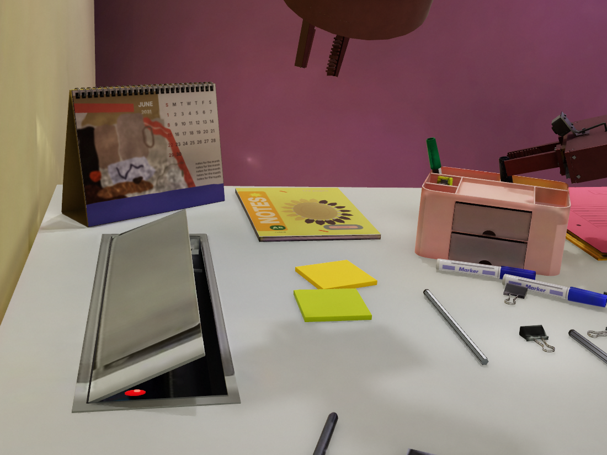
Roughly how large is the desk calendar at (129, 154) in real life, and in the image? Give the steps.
Actual span ≈ 23.6 cm
Endpoints: (64, 158), (221, 150)
Span in the image = √((221 - 64)² + (158 - 150)²) = 157 px
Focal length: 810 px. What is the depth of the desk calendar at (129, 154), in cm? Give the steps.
Depth = focal length × actual span / span in the image = 810 × 23.6 / 157 = 121.8 cm
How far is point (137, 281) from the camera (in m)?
0.896
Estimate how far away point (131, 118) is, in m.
1.147
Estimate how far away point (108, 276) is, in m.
0.943
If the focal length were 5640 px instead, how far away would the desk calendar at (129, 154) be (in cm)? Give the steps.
Depth = focal length × actual span / span in the image = 5640 × 23.6 / 157 = 847.8 cm
